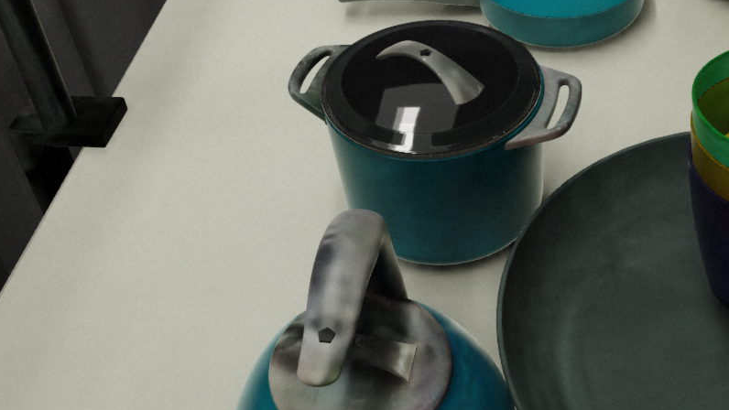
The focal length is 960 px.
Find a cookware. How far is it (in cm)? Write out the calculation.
Location: (393, 77)
Endpoints: (320, 95), (541, 83)
Size in the image = sqrt((541 - 320)^2 + (95 - 83)^2) = 221 px
Real size: about 11.0 cm
Distance = focal length * real size / size in the image = 960 * 11.0 / 221 = 47.8 cm
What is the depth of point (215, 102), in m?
0.643
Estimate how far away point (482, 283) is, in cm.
49.0
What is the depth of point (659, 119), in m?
0.569
